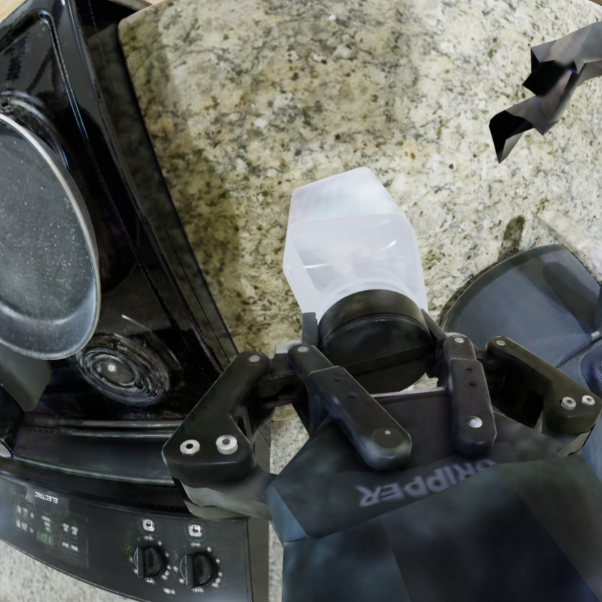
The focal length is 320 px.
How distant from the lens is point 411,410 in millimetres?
86

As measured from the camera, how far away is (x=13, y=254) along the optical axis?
0.233 meters

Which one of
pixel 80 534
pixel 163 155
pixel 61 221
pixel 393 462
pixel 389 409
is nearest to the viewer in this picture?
pixel 393 462

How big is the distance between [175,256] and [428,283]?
286 millimetres

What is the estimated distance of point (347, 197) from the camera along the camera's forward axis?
7.86 inches

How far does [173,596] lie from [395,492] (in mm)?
422

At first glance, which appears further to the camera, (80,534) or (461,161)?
(80,534)

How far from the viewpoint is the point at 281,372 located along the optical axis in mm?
115

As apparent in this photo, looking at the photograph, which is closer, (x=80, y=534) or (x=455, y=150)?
(x=455, y=150)

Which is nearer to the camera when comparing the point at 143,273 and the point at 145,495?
the point at 143,273

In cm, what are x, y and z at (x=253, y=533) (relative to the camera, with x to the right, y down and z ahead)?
(-5.8, 29.0, 31.8)

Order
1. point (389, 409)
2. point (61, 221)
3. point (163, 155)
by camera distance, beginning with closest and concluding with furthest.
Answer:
point (389, 409) < point (61, 221) < point (163, 155)

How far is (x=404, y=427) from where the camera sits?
0.080m

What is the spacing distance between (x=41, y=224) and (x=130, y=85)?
153 millimetres

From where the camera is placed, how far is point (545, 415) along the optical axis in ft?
0.255

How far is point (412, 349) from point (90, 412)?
1.797 feet

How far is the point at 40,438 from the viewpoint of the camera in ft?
1.494

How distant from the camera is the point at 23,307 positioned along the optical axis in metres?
0.276

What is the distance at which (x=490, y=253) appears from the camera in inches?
13.25

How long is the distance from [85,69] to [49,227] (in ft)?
0.477

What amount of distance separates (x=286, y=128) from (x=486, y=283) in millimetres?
274

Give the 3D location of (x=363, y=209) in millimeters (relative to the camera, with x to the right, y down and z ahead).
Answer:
(36, -52, 175)

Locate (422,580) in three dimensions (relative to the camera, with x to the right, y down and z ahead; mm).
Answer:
(15, 34, 26)
